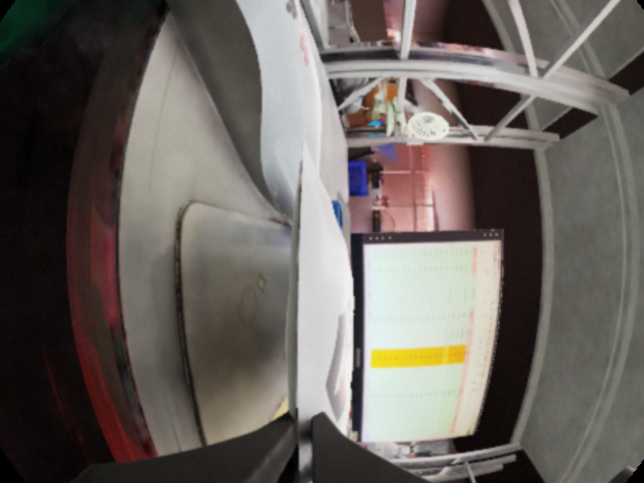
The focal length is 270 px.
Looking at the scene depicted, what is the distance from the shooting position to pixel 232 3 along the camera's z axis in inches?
3.60

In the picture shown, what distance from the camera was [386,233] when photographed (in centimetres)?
52.3

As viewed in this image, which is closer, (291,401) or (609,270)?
(291,401)

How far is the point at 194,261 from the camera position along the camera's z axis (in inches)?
6.22

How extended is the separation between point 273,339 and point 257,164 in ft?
0.622

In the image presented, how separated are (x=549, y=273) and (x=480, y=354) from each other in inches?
38.78

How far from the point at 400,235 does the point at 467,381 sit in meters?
0.383

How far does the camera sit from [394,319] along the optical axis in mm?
527

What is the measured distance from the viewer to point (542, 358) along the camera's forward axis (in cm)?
102.2

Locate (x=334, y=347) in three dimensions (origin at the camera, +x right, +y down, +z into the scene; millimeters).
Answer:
(4, 36, 86)

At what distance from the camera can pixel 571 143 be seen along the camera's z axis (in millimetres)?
799

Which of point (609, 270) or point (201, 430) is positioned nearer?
point (201, 430)

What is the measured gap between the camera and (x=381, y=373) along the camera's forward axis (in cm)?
53.6

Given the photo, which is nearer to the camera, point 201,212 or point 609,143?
point 201,212

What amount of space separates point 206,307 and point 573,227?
142.9cm

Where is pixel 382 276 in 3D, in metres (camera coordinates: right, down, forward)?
(0.122, 0.070, 0.528)

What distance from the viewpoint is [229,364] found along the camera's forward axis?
0.626 ft

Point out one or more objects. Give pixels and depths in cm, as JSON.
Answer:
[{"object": "parcel bag", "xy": [330, 362], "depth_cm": 8.2}, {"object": "monitor", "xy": [416, 276], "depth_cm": 51.5}]
